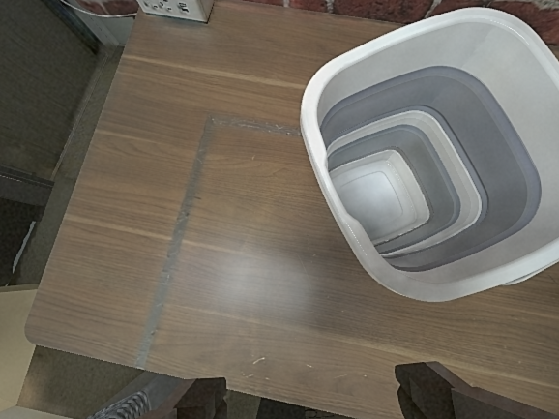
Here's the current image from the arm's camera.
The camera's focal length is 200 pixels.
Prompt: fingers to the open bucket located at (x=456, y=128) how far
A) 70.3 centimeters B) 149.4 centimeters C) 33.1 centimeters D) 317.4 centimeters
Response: C

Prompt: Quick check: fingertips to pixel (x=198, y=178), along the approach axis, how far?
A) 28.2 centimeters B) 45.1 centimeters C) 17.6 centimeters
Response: A

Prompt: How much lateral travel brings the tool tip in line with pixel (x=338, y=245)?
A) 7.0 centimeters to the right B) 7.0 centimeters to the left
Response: A

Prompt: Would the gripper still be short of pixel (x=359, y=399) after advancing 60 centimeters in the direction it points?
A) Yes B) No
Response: B

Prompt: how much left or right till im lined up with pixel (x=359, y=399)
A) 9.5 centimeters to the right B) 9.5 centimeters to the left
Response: A

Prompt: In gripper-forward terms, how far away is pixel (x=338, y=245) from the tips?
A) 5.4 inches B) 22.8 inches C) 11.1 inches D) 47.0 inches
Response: C

